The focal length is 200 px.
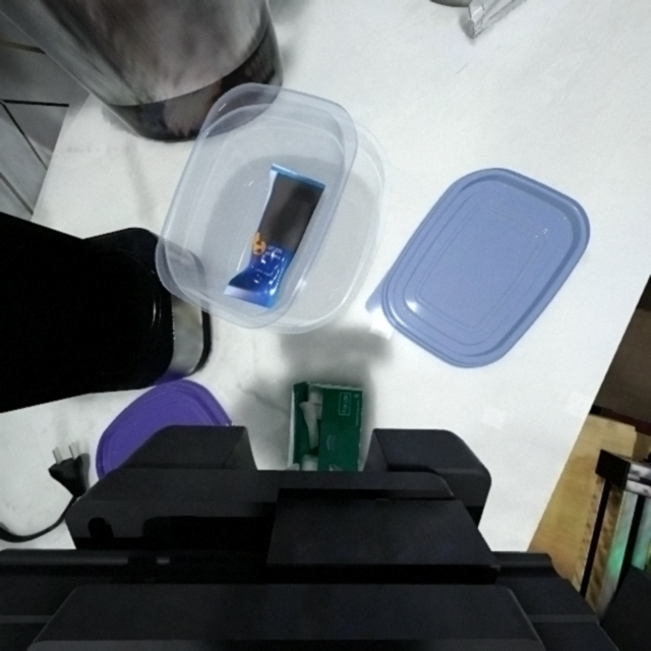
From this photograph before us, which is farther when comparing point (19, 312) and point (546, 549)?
point (546, 549)

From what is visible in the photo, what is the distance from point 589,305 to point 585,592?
1.514 ft

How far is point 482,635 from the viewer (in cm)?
2.0

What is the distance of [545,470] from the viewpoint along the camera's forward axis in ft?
0.52

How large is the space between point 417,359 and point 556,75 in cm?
25.9

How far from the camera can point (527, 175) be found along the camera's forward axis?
168 mm

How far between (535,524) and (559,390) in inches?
4.22

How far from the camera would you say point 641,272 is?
0.15 metres

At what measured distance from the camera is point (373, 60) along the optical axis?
7.64 inches

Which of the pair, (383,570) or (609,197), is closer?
(383,570)

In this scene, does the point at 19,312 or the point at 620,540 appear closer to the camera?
the point at 19,312

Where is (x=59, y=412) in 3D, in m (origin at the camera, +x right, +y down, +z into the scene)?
(-0.325, 0.106, 0.248)

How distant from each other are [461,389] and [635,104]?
0.26 m

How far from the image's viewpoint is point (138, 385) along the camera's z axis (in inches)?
6.79

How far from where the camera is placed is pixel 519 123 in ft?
0.56

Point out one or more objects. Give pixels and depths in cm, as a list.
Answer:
- blue lid (507, 222): 16.8 cm
- snack bar (297, 194): 18.2 cm
- black power cord (72, 478): 22.4 cm

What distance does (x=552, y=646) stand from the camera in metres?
0.02

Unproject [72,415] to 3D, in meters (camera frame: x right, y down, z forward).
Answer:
(-0.304, 0.108, 0.245)
